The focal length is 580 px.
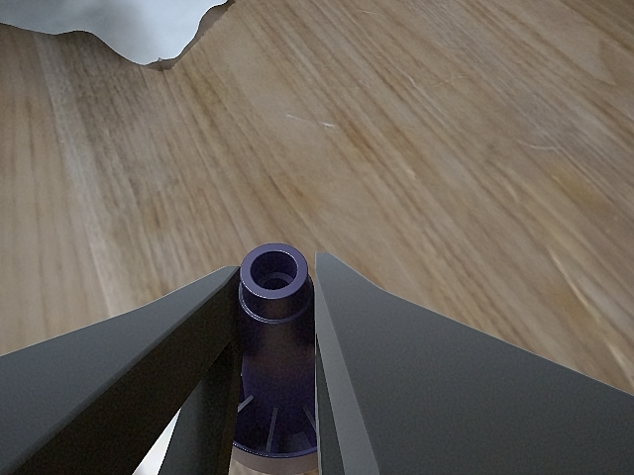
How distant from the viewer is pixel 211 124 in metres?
0.273

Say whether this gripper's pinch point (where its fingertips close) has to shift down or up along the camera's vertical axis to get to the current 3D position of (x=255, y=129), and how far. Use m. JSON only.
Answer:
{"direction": "up", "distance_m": 0.061}

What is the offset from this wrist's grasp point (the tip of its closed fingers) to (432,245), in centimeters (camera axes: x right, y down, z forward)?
(5.3, -0.6, 12.6)

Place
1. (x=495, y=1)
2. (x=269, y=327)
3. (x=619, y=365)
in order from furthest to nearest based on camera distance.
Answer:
(x=495, y=1) → (x=619, y=365) → (x=269, y=327)

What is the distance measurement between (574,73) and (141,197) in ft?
0.732

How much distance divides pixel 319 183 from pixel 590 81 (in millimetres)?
154

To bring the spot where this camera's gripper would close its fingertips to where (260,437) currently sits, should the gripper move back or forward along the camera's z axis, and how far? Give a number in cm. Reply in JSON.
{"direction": "forward", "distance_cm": 1.8}

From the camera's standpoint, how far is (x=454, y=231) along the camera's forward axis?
234 millimetres

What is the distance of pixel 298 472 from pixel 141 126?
0.203 m

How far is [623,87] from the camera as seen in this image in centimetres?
29.0

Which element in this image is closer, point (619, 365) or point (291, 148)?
point (619, 365)

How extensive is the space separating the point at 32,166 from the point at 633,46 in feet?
1.017

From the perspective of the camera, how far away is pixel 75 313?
8.30 inches

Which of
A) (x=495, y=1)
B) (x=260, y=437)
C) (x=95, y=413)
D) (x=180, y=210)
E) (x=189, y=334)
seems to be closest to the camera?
(x=95, y=413)

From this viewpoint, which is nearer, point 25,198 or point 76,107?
point 25,198

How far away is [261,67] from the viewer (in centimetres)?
30.0

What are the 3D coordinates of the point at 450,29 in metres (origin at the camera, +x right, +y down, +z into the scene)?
(0.074, -0.116, 0.321)

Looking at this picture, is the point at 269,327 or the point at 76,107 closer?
the point at 269,327

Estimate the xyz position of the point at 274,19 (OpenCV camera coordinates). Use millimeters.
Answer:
(-24, -123, 327)

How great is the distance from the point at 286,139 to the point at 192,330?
0.208 meters

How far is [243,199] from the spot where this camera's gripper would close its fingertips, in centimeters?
14.6

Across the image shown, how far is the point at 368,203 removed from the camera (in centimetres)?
24.3

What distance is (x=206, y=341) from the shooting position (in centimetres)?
7.3

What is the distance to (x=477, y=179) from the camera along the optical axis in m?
0.251

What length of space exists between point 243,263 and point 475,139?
0.666 feet

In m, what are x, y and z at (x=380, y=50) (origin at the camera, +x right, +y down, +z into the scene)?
(0.034, -0.100, 0.308)

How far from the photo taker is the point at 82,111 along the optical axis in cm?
27.9
